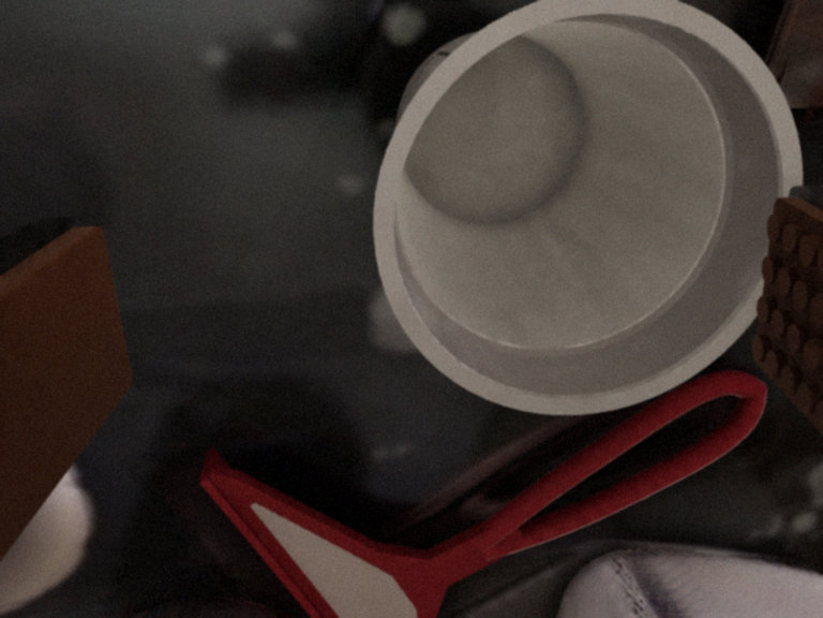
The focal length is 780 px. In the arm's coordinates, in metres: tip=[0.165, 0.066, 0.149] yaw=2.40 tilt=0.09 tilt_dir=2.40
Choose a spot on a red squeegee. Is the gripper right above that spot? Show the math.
Red squeegee: at (282, 523)
Where the gripper would land: (397, 153)
Error right in the picture: about -0.040 m
Error up in the picture: about -0.116 m
Picture right, in the arm's axes = (cos(yaw), sin(yaw)) = (cos(2.40), sin(2.40)) = (-0.737, 0.675)
Picture up, in the arm's axes = (-sin(yaw), cos(yaw)) = (-0.675, -0.737)
Move = error right * picture right + error up * picture up = -0.040 * (-0.737, 0.675) + (-0.116) * (-0.675, -0.737) = (0.108, 0.058) m
New position = tip + move = (0.165, 0.066) + (0.108, 0.058) = (0.273, 0.124) m
Length of the move = sqrt(0.108^2 + 0.058^2) = 0.123 m
Lined up (within 0.02 m)? 0.123 >= 0.02, so no
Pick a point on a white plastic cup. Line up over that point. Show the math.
White plastic cup: at (586, 225)
Where the gripper would land: (397, 153)
Error right in the picture: about 0.047 m
Error up in the picture: about -0.023 m
Picture right, in the arm's axes = (cos(yaw), sin(yaw)) = (cos(2.40), sin(2.40)) = (-0.737, 0.675)
Picture up, in the arm's axes = (-sin(yaw), cos(yaw)) = (-0.675, -0.737)
Move = error right * picture right + error up * picture up = 0.047 * (-0.737, 0.675) + (-0.023) * (-0.675, -0.737) = (-0.019, 0.049) m
New position = tip + move = (0.165, 0.066) + (-0.019, 0.049) = (0.146, 0.115) m
Length of the move = sqrt((-0.019)^2 + 0.049^2) = 0.053 m
Lined up before the move (within 0.02 m)? 0.053 >= 0.02, so no
